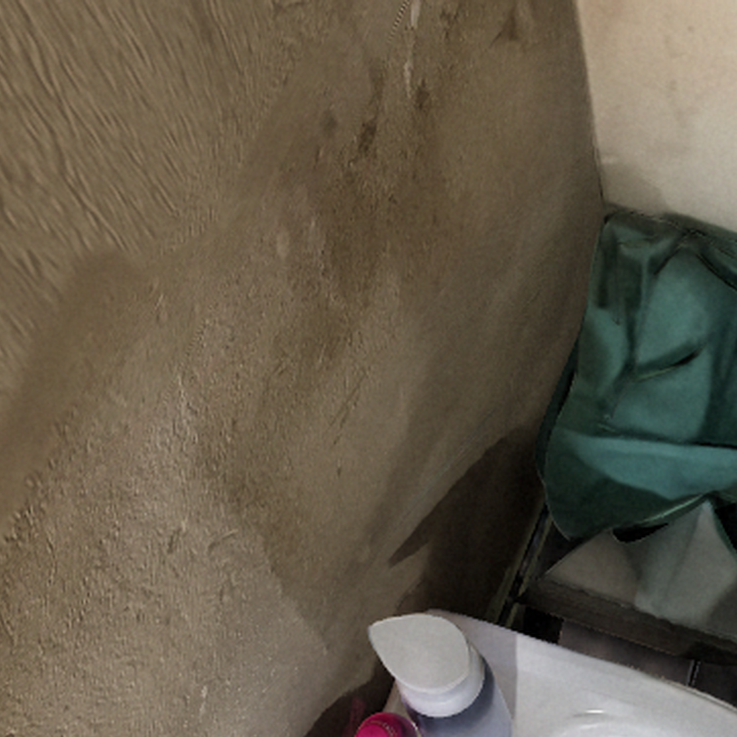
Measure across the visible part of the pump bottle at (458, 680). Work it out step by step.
Physical span ≈ 5.8 cm
Opposite edges: (405, 709), (489, 665)
Apparent span = √((489 - 405)² + (709 - 665)²) = 95 px
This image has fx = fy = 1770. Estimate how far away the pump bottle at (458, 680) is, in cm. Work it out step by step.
Depth = focal length · physical span / apparent span = 1770 · 5.8 / 95 = 108.1 cm
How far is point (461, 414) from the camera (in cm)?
116.5
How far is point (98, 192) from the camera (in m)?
0.622
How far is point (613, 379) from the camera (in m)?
1.299
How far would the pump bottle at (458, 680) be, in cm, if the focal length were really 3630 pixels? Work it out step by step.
Depth = focal length · physical span / apparent span = 3630 · 5.8 / 95 = 221.6 cm
